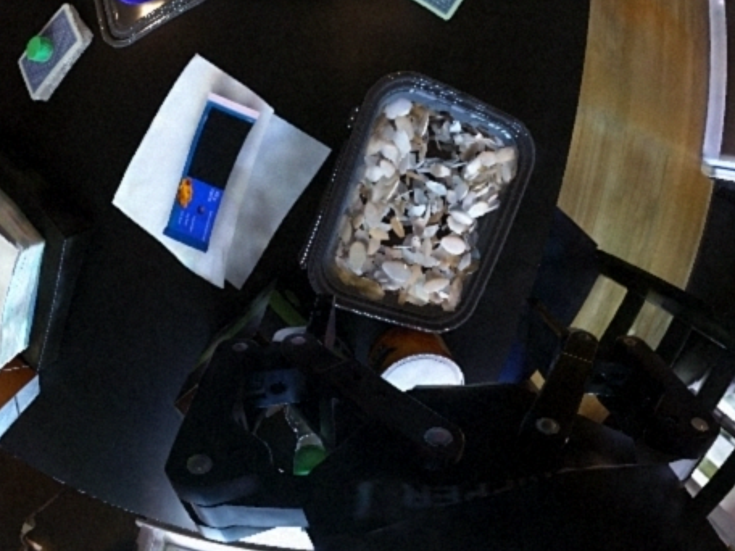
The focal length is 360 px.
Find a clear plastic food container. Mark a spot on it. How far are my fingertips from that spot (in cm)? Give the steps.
Where the fingertips would meet: at (427, 304), depth ≈ 16.9 cm
Clear plastic food container: at (431, 155), depth ≈ 28.4 cm
Forward = object depth - fingertip depth = 28.4 - 16.9 = 11.5 cm
Right of the fingertips ≈ 1.8 cm
Down from the fingertips ≈ -9.8 cm
Straight-line distance = √(forward² + right² + down²) = √(11.5² + 1.8² + (-9.8)²) = 15.2 cm
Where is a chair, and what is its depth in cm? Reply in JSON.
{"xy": [576, 258], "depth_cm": 69.8}
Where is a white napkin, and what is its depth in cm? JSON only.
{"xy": [274, 171], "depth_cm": 30.2}
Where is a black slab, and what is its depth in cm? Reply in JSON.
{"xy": [60, 223], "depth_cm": 24.9}
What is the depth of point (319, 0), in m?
0.269
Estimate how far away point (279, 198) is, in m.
0.309
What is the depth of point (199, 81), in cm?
27.0
